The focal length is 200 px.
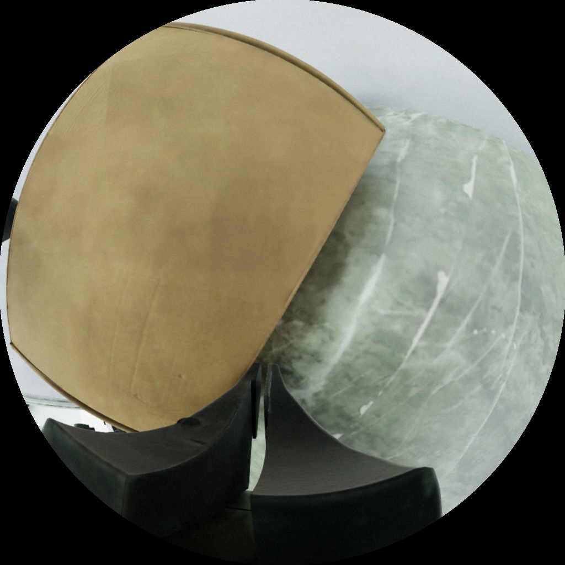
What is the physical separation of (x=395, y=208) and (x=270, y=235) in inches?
3.46

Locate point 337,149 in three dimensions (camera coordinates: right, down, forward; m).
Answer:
(0.027, -0.065, 0.078)

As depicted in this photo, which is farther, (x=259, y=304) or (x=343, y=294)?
(x=343, y=294)

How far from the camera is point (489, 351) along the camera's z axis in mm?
59

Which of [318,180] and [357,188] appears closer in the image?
[318,180]

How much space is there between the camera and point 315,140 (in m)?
0.074

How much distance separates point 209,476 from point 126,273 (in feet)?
0.261

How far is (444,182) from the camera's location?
0.089 metres

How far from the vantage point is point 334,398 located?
10.0cm

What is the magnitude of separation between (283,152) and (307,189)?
0.020 m

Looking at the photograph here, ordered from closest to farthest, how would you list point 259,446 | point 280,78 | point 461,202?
point 280,78 → point 461,202 → point 259,446

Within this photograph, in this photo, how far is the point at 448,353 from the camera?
0.240 ft

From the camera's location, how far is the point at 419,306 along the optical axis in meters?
0.089

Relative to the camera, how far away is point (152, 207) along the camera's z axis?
6.2 centimetres

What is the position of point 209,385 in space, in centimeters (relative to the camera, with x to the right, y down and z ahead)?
(-3.9, 5.5, 8.9)

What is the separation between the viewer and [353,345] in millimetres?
103

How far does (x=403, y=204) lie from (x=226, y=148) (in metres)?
0.109
